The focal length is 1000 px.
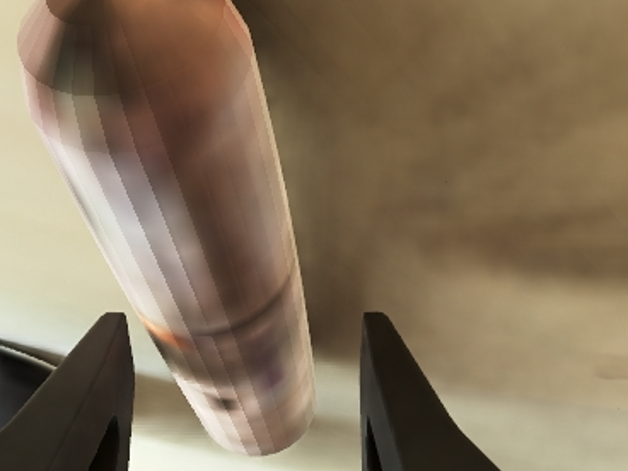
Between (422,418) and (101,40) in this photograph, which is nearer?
(101,40)

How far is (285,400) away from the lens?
0.161 metres

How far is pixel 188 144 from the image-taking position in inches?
3.70

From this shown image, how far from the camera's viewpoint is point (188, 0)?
0.091 meters

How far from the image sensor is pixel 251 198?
106mm

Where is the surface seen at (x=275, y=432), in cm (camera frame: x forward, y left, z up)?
(17.4, 0.7, -3.5)

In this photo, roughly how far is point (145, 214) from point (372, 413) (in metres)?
0.044

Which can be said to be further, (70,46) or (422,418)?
(422,418)

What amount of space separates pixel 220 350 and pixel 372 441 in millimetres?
25

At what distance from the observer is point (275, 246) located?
0.117m

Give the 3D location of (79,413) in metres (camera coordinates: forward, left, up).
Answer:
(0.113, 0.027, -0.021)

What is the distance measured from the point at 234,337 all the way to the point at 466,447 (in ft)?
0.114

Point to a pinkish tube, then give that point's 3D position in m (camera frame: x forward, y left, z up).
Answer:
(203, 270), at (0.110, 0.012, -0.004)

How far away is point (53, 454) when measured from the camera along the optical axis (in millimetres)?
104

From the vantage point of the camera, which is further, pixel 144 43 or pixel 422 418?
pixel 422 418

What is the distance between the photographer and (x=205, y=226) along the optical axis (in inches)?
4.08

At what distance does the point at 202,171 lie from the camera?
9.7 centimetres
